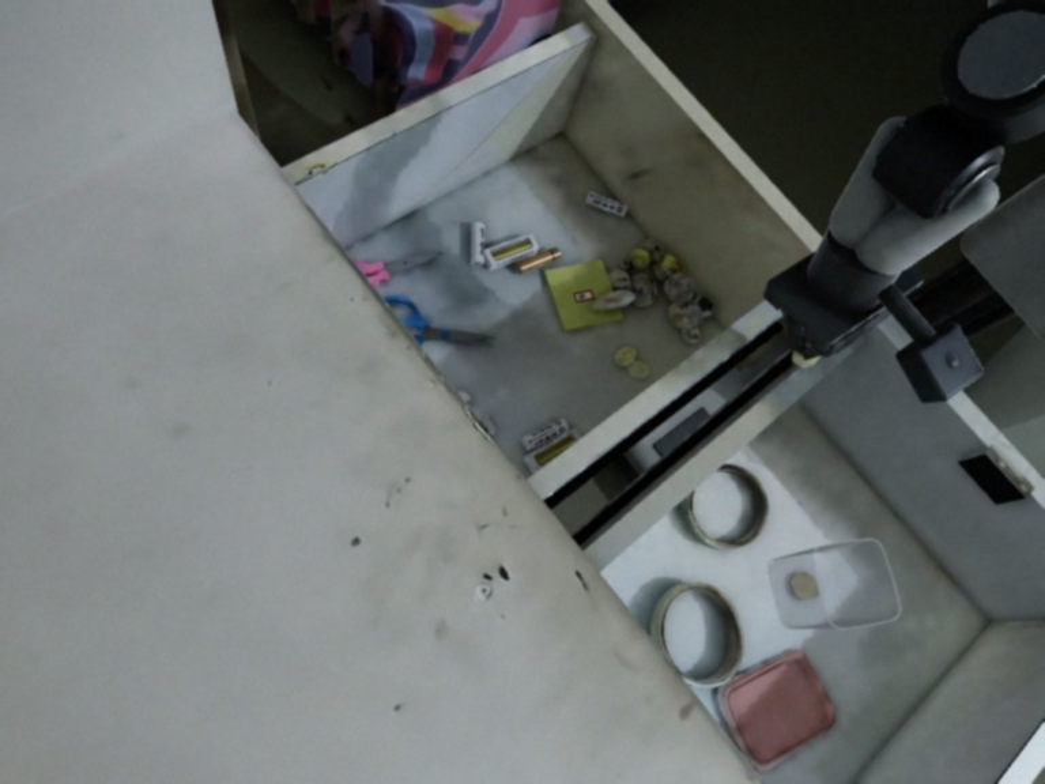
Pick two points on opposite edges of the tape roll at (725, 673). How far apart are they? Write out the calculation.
Actual span ≈ 9.7 cm
Opposite edges: (668, 590), (734, 674)
Apparent span = √((734 − 668)² + (674 − 590)²) = 107 px
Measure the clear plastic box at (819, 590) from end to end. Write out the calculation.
Actual span ≈ 11.4 cm
Opposite edges: (774, 599), (893, 576)
Apparent span = √((893 − 774)² + (599 − 576)²) = 121 px
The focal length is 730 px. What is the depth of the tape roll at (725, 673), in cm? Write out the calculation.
Distance = focal length × actual span / apparent span = 730 × 9.7 / 107 = 66.2 cm
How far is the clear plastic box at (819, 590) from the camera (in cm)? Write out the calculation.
Distance = focal length × actual span / apparent span = 730 × 11.4 / 121 = 68.8 cm
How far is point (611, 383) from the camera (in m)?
0.80
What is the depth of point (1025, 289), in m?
0.82
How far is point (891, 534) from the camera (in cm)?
79.0
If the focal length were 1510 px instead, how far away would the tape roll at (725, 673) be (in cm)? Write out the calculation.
Distance = focal length × actual span / apparent span = 1510 × 9.7 / 107 = 136.9 cm
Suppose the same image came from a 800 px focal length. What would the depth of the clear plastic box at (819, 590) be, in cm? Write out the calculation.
Distance = focal length × actual span / apparent span = 800 × 11.4 / 121 = 75.4 cm
